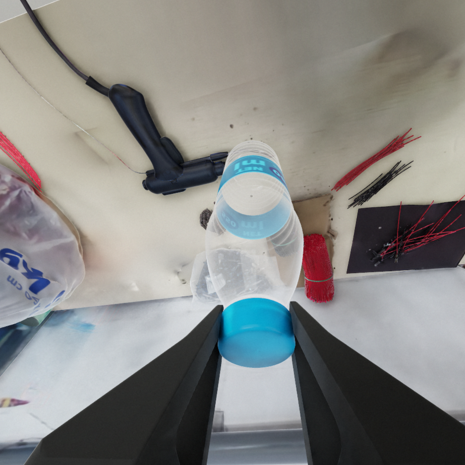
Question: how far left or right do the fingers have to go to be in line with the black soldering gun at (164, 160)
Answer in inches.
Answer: left 5.0 inches

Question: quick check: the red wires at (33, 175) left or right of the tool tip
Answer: left

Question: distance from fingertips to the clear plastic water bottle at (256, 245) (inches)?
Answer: 1.3 inches

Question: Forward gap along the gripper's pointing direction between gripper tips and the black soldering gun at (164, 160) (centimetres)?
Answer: 24.2 centimetres

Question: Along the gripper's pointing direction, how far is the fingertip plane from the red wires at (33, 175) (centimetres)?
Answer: 27.0 centimetres

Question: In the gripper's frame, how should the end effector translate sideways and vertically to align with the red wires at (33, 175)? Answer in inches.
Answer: left 13.5 inches, up 0.9 inches

